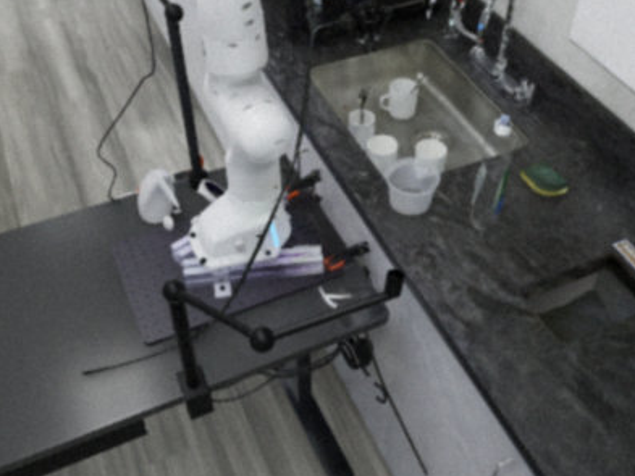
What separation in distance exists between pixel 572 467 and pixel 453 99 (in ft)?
3.775

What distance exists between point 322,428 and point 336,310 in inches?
45.21

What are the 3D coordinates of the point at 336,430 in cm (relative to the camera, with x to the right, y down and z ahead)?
(5.8, 56.4, 223.7)

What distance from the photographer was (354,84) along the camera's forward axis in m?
2.137

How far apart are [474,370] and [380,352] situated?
1.792 ft

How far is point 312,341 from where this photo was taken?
1.559 m

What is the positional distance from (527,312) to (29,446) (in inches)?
37.89

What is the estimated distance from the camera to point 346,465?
2070 mm

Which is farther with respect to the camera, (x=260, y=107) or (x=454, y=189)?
(x=454, y=189)

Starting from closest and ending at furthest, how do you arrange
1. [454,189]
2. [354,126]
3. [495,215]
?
[495,215] → [454,189] → [354,126]

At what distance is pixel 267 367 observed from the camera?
5.022ft

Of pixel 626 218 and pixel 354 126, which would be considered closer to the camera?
pixel 626 218

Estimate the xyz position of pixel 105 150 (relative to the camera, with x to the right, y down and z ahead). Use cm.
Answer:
(-87.0, -36.1, 311.2)

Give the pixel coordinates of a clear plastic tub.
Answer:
[416,187]

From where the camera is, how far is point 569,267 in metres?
1.526

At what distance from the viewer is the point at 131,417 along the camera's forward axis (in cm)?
144.7

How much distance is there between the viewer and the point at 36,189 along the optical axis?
2.957m

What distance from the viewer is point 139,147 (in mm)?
3124
